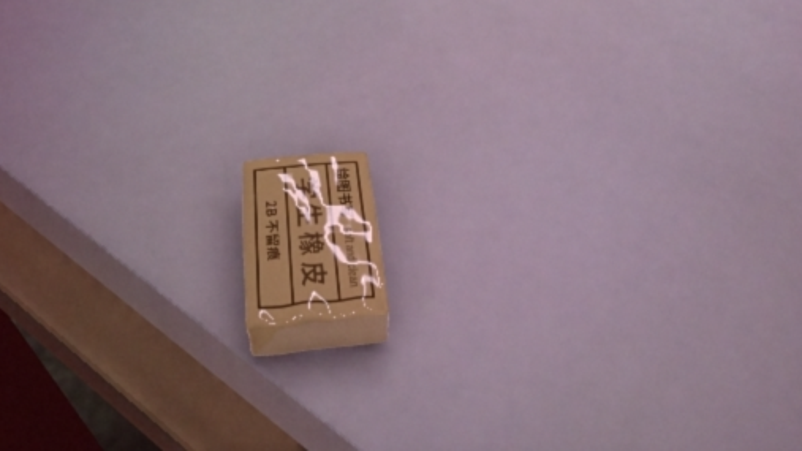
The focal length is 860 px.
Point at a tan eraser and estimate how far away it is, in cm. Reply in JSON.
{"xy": [293, 293], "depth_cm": 13.3}
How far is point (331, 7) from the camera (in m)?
0.19
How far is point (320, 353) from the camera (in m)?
0.14
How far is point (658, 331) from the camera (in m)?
0.14
